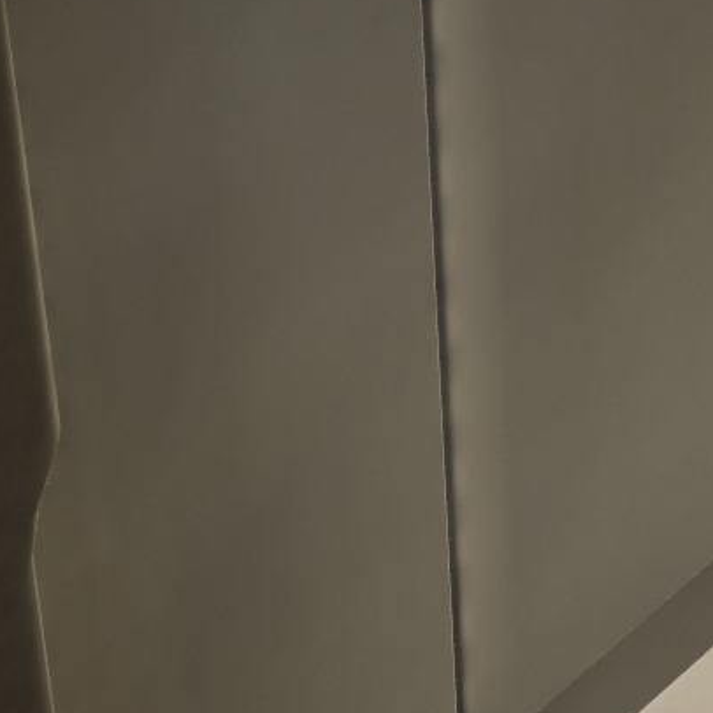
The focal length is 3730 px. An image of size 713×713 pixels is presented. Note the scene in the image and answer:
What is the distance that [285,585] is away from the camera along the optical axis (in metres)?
1.35

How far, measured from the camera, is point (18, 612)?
59.5cm

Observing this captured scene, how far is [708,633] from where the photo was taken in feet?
5.65

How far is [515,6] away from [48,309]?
0.777 feet

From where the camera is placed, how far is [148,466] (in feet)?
4.13

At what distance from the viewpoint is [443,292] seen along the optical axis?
136.3cm

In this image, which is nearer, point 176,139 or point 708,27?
point 176,139

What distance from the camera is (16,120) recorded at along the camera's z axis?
55.5 cm

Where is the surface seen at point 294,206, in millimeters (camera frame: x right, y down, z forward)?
(-21, -51, 1269)

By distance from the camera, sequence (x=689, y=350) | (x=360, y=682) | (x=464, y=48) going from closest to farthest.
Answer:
(x=464, y=48), (x=360, y=682), (x=689, y=350)

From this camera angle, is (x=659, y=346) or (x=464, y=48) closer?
(x=464, y=48)

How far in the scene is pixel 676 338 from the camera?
1.51 meters

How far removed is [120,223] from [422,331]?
0.629 feet

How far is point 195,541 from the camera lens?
4.256 ft

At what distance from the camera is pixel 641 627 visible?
167.0 cm

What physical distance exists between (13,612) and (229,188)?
650 mm

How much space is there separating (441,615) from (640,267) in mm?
157

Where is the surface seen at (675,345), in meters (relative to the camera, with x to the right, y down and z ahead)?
(0.129, -0.005, 1.508)

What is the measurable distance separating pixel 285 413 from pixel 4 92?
766 millimetres

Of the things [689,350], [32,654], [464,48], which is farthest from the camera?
[689,350]

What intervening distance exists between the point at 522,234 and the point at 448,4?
123 millimetres

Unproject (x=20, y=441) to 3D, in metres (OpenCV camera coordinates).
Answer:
(-0.052, 0.013, 0.580)
